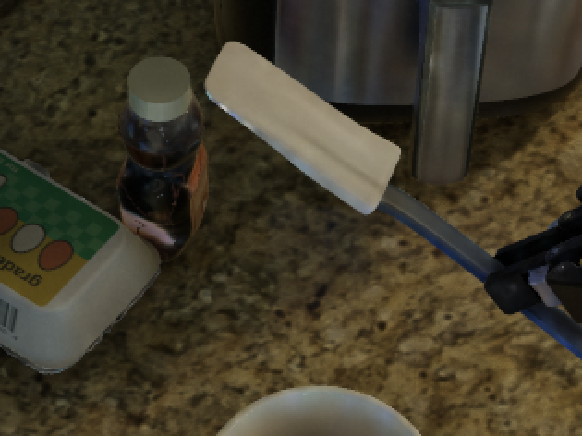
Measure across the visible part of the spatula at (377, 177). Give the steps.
True span ≈ 15.5 cm
Endpoints: (211, 68), (482, 247)
Span in the image = √((482 − 211)² + (247 − 68)²) = 325 px
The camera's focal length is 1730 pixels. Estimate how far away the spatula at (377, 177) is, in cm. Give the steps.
Distance = focal length × true span ÷ span in the image = 1730 × 15.5 ÷ 325 = 82.5 cm
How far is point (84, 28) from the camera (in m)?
1.196
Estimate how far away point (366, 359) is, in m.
1.049
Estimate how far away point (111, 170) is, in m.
1.121
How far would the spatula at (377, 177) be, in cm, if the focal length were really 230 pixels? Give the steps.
Distance = focal length × true span ÷ span in the image = 230 × 15.5 ÷ 325 = 11.0 cm
